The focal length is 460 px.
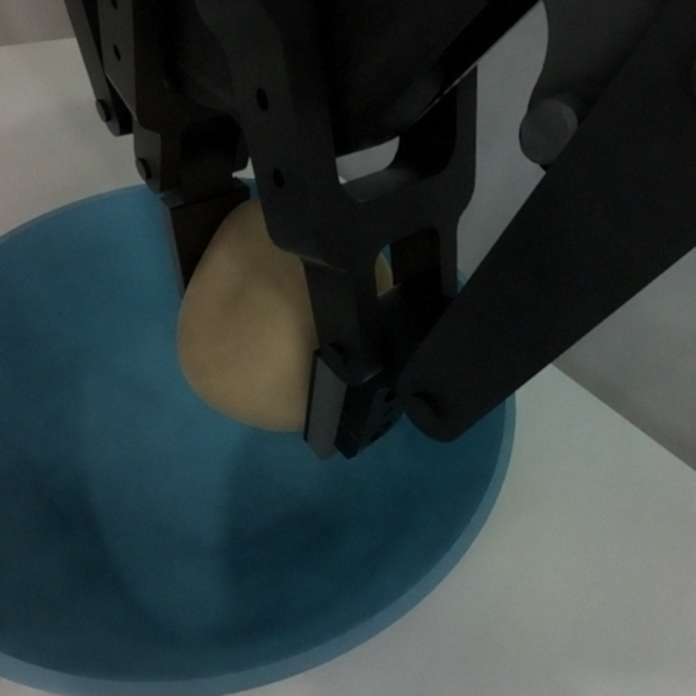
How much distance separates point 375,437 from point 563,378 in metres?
0.151

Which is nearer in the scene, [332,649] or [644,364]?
[332,649]

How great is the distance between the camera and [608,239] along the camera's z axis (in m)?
0.036

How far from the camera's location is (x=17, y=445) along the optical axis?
134 mm

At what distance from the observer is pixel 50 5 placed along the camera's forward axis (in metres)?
0.603

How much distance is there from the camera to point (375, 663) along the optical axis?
0.138 m

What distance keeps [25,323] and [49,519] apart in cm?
5.9

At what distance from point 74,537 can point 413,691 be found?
0.109 meters

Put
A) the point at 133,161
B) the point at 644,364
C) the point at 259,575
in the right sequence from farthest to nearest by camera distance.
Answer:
the point at 133,161
the point at 644,364
the point at 259,575

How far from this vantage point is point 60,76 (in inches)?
14.65

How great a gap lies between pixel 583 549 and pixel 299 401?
0.433 ft

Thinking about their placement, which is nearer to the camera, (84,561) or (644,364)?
(84,561)

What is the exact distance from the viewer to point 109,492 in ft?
0.493

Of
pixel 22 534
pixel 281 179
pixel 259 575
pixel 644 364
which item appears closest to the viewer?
pixel 281 179

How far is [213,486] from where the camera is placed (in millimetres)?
163

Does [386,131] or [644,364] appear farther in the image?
[644,364]

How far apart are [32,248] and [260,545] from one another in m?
0.117

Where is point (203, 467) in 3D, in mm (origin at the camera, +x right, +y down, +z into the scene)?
(-53, 44, 167)

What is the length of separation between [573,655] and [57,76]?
498 mm

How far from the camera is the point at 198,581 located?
0.136 meters

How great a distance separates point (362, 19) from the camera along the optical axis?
0.150 ft

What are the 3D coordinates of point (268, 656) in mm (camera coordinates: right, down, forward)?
(-15, 59, 87)

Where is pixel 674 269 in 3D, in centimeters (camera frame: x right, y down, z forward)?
(13.5, -3.3, 18.8)
